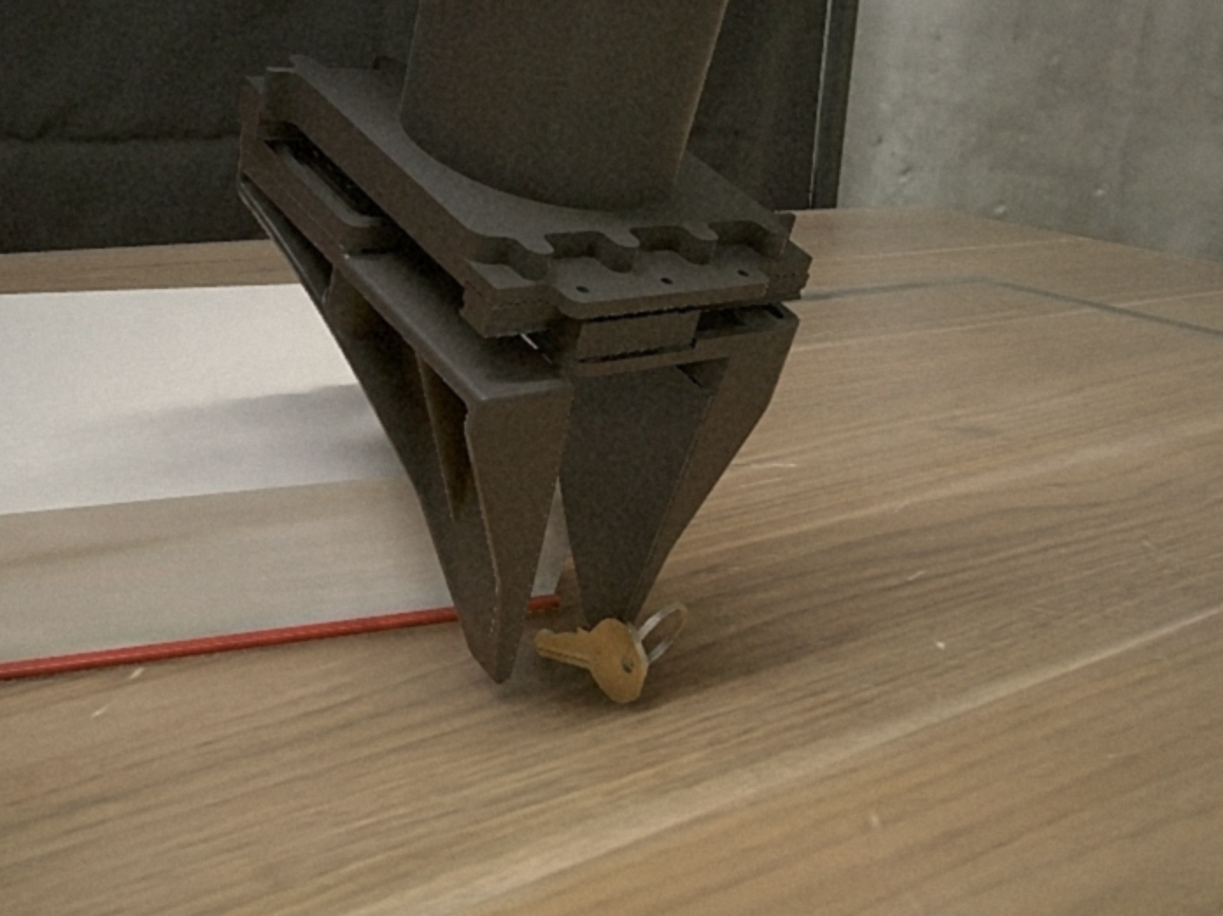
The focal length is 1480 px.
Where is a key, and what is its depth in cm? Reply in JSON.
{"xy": [614, 643], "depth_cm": 32.2}
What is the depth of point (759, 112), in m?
1.105
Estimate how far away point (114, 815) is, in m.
0.269
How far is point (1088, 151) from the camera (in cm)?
108.7
